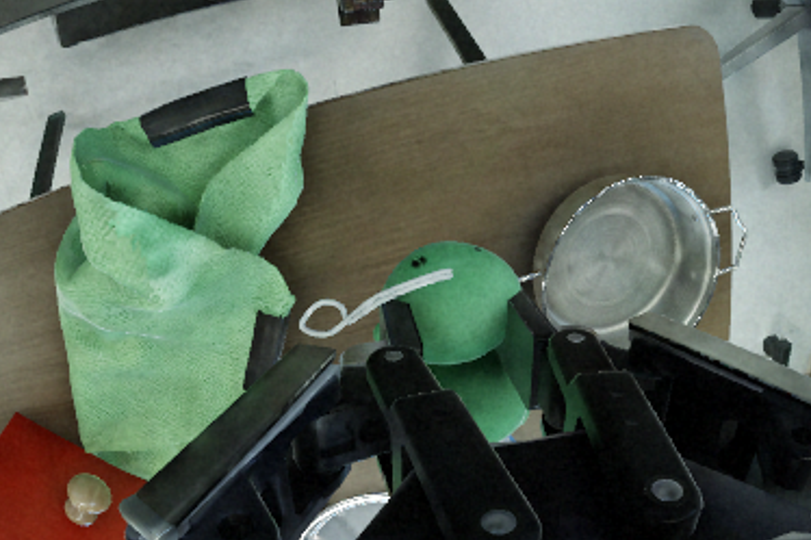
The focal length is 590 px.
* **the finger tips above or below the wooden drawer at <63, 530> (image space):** Above
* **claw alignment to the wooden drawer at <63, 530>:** Left 17 cm / down 13 cm
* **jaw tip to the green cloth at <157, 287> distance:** 10 cm
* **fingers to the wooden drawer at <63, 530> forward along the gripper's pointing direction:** 4 cm
